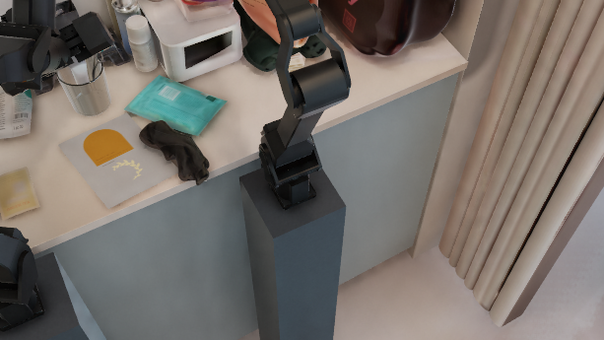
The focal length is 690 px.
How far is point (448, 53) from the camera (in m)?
1.452
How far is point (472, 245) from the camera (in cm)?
194.9
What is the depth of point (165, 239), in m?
1.326
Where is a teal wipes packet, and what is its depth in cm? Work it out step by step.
Position in the image: (175, 102)
Edges: (140, 91), (211, 119)
Apparent size = √((211 - 140)² + (119 - 91)²) = 76 px
True size ≈ 15.1 cm
Distance from the camera = focal length × true size / apparent size = 690 × 15.1 / 76 = 137.1 cm
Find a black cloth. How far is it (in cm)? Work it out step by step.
Position in the image: (180, 152)
Edges: (168, 160), (191, 137)
Apparent size = √((191 - 168)² + (160 - 137)²) = 33 px
True size ≈ 5.8 cm
Distance from the camera = focal length × true size / apparent size = 690 × 5.8 / 33 = 121.3 cm
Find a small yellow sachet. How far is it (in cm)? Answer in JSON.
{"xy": [12, 189], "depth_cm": 116.3}
